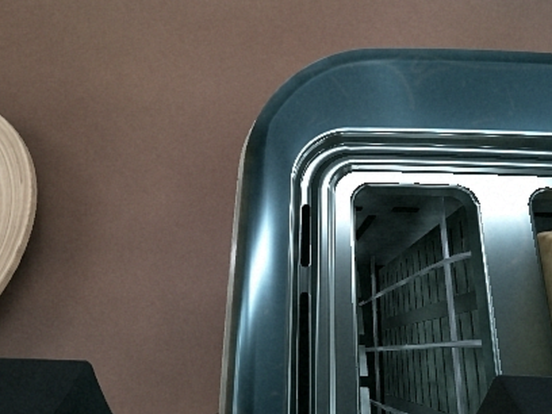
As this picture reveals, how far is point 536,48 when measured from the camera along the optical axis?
0.542 metres

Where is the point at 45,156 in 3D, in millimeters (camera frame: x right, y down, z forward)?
(-237, -52, 447)

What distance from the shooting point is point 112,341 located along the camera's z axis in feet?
1.200

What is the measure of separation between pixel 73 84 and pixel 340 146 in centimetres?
44.9

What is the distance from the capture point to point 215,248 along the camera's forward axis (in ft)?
1.336

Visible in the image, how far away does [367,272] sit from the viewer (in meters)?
0.271

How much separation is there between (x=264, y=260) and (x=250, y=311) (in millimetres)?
14

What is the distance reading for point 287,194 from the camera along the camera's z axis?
12.6 centimetres

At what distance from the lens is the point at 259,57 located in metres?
0.519

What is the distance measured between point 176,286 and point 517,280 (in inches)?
12.39

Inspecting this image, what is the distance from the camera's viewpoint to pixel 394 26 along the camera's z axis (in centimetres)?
55.1

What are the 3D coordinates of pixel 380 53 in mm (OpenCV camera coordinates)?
(35, -51, 146)

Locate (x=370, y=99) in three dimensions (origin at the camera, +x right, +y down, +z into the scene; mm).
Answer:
(30, -34, 138)

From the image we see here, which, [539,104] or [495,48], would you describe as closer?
[539,104]

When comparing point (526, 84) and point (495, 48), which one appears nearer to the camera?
point (526, 84)

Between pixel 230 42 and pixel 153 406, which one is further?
pixel 230 42

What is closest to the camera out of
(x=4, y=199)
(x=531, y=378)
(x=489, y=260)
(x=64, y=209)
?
(x=531, y=378)

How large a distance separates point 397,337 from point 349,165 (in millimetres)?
131

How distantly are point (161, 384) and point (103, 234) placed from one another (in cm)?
14.9

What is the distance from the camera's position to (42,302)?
1.242ft

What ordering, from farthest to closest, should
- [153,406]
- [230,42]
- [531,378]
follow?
[230,42]
[153,406]
[531,378]

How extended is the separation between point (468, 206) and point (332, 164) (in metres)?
0.043

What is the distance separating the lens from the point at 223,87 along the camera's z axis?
497mm
